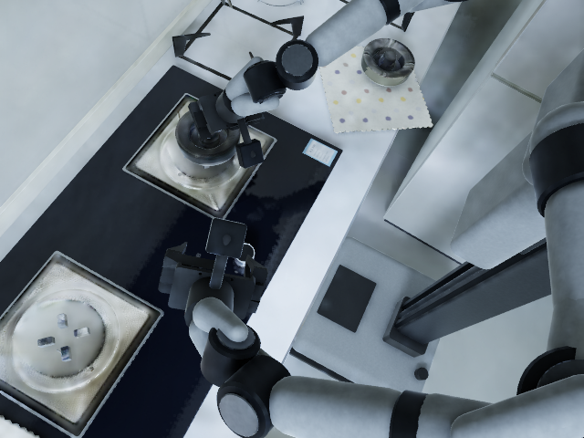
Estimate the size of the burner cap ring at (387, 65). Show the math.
Actual size ~ 12.2 cm
Opposite edges: (364, 50), (410, 74)
Apparent size = sqrt((410 - 364)**2 + (74 - 50)**2) = 52 px
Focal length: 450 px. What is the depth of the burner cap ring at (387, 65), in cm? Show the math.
Distance from the camera = focal length * actual size / apparent size = 450 * 12.2 / 52 = 105.6 cm
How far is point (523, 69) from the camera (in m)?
1.053
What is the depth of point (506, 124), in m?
1.197
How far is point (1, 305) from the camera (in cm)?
74.9
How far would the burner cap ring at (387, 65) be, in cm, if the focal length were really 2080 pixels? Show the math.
Distance from the camera = focal length * actual size / apparent size = 2080 * 12.2 / 52 = 488.0 cm
